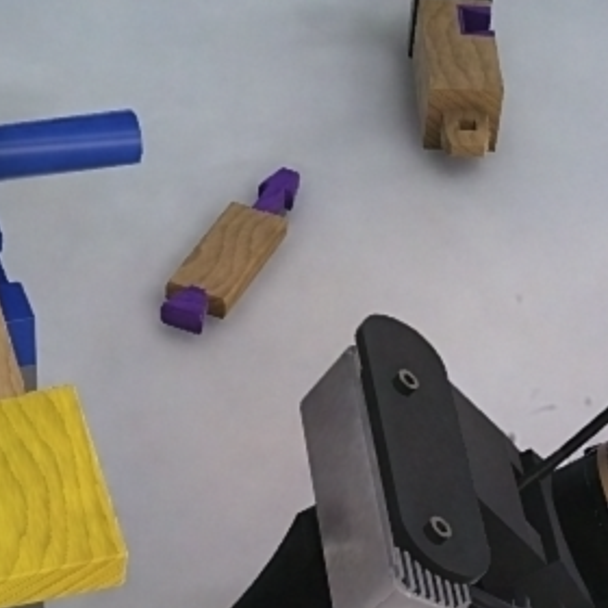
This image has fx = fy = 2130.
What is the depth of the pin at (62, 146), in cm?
57.1
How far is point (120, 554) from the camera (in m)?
0.50
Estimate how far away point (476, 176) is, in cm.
86.1
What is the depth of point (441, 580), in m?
0.45
